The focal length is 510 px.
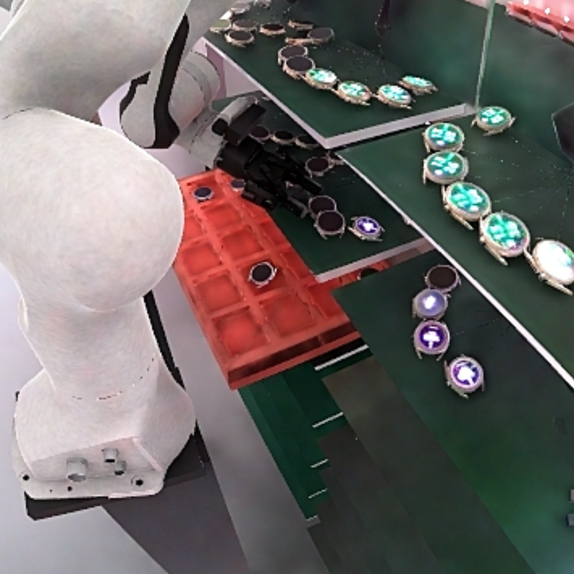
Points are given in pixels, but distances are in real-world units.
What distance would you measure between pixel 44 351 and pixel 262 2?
904mm

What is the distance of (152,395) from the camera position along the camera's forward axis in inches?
18.56

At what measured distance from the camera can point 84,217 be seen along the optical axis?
24.2 centimetres

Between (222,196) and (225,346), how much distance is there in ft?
1.399

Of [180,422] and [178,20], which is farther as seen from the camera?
[180,422]

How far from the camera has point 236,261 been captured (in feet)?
3.285

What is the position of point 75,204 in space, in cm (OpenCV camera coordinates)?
(-10.7, -4.0, 24.1)

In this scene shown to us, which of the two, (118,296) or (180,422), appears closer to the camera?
(118,296)

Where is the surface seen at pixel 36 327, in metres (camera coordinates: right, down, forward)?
(-0.181, 0.034, 0.343)

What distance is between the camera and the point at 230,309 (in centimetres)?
91.5

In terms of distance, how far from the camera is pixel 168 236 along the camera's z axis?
28.2cm

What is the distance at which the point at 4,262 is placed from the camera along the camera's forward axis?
0.286 meters

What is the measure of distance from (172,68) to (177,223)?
0.390 meters

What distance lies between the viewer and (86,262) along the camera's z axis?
250 mm

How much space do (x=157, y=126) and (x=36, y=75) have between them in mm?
386

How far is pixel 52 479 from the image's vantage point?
498mm

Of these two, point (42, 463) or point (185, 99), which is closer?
point (42, 463)
